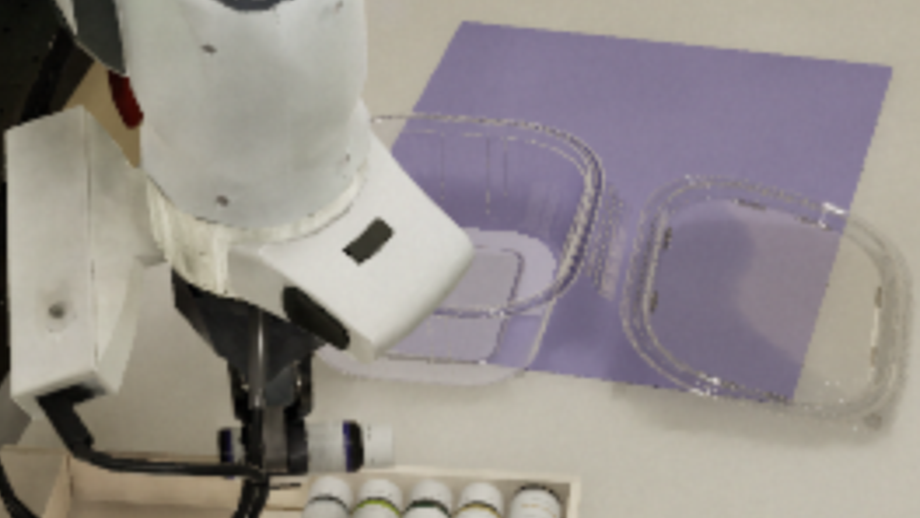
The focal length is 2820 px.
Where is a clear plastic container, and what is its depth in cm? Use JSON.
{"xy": [827, 299], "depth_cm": 143.9}
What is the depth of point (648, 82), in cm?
164.4
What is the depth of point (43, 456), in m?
1.380
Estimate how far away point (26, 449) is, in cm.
138.6
